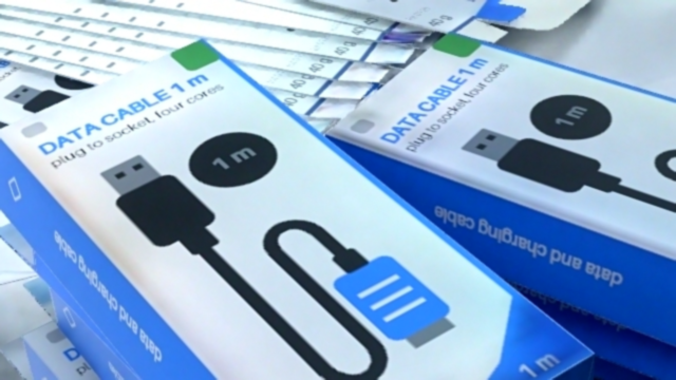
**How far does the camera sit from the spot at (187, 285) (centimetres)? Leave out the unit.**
29.5

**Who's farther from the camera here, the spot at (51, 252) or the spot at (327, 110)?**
spot at (327, 110)

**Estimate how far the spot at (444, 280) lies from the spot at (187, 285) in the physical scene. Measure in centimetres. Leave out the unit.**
5.4

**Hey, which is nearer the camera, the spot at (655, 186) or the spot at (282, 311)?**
spot at (282, 311)

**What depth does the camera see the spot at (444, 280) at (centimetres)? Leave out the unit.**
28.9

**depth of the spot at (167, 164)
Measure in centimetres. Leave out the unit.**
33.0

